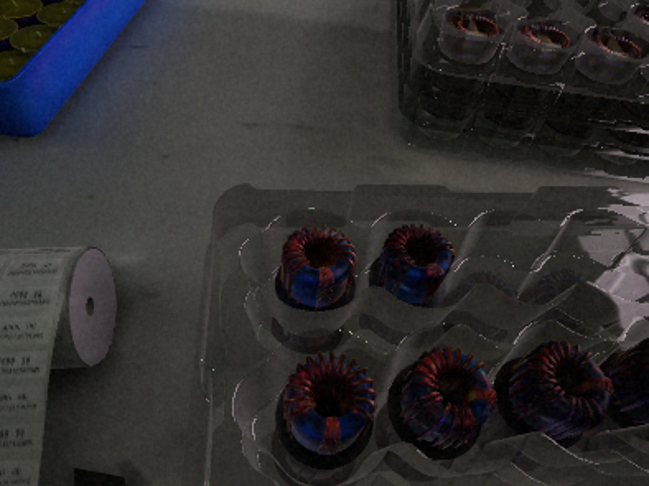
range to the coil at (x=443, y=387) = 6 inches
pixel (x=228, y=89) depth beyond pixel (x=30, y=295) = 7 inches
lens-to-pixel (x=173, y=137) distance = 11 inches
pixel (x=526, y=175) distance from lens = 12 inches
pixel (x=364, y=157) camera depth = 12 inches
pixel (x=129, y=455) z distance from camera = 7 inches
